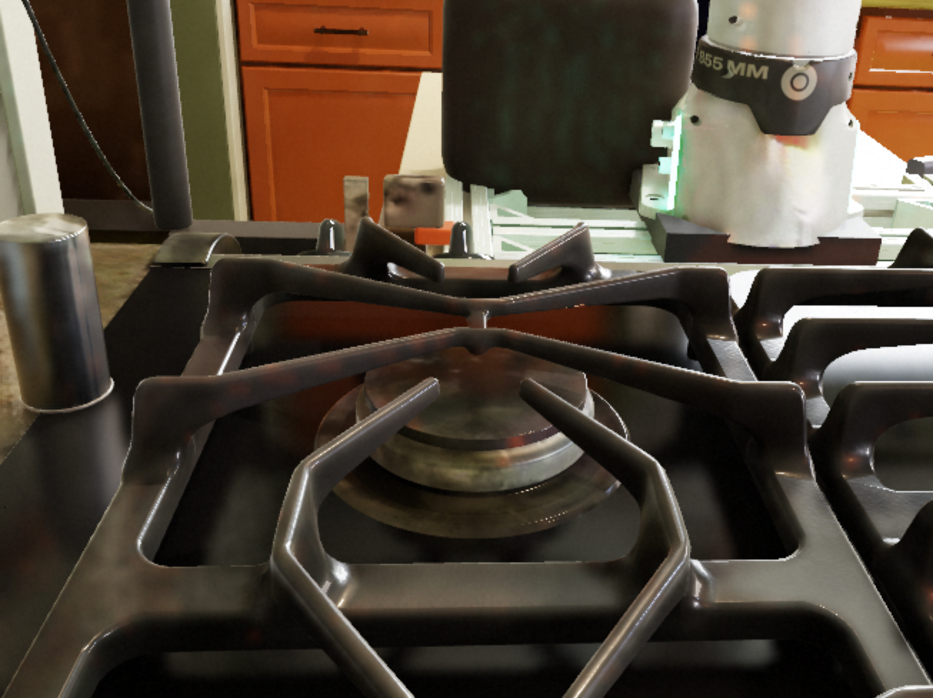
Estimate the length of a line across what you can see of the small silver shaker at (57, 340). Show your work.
Actual span ~ 7.9 cm
Edge pixels: (36, 214), (69, 412)
Span in the image = sqrt((69 - 36)**2 + (412 - 214)**2) = 201 px
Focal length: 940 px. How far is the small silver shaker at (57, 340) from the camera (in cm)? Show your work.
Depth = focal length * actual span / span in the image = 940 * 7.9 / 201 = 36.9 cm
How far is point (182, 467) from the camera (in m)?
0.304
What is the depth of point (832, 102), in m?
0.687
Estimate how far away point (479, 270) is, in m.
0.462
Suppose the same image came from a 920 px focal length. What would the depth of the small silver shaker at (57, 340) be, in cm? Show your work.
Depth = focal length * actual span / span in the image = 920 * 7.9 / 201 = 36.2 cm
